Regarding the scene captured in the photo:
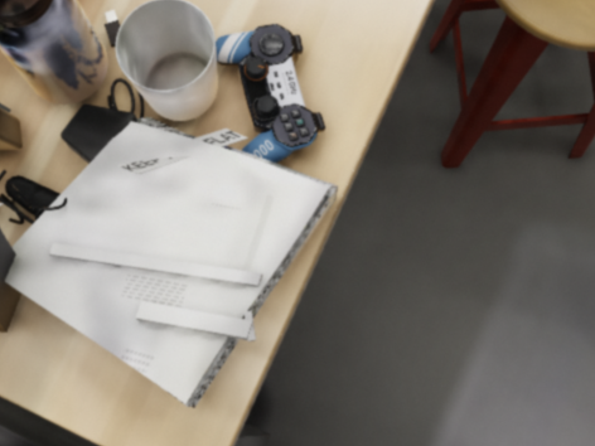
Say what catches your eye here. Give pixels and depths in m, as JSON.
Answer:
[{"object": "white papers", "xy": [141, 287], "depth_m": 0.896}, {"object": "dark bottle", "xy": [77, 72], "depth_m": 0.952}]

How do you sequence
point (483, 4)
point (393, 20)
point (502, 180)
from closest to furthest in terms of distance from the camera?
point (393, 20), point (483, 4), point (502, 180)

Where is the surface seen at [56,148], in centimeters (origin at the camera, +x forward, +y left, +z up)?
(101.1, 26.3, 8.2)

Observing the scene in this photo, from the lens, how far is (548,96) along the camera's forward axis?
208.9 centimetres

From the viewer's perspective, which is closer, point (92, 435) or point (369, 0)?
point (92, 435)

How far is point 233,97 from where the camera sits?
1.019m

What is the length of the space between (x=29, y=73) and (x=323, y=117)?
0.310 m

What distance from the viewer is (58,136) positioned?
3.326 feet

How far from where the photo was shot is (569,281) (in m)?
2.006

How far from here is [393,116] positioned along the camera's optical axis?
82.41 inches

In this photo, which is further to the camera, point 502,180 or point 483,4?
point 502,180

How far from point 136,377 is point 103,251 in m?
0.142

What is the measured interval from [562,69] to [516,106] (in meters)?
0.130

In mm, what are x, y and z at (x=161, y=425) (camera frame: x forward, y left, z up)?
(945, 137, -205)

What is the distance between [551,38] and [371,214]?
0.723 metres

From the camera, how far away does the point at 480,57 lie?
83.18 inches

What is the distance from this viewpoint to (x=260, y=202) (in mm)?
920

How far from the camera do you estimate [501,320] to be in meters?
1.995
